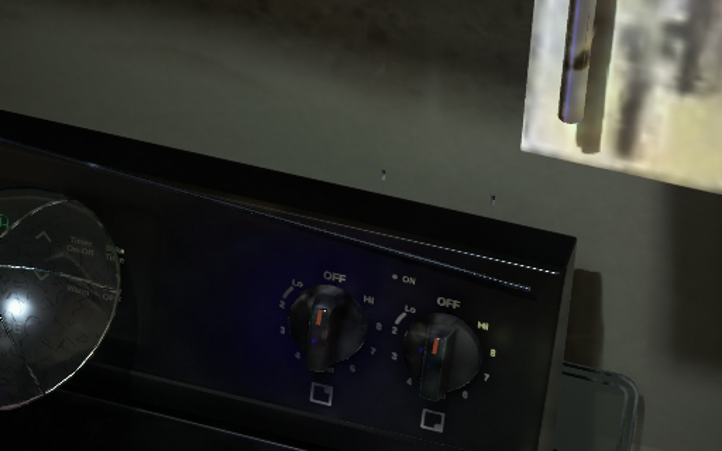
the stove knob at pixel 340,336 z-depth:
1.66 m.
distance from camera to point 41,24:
1.74 m.
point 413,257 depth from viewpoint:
1.61 m.
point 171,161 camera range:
1.68 m.
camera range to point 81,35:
1.74 m.
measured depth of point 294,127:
1.74 m.
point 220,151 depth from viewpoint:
1.77 m.
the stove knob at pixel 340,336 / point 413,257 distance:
0.08 m.
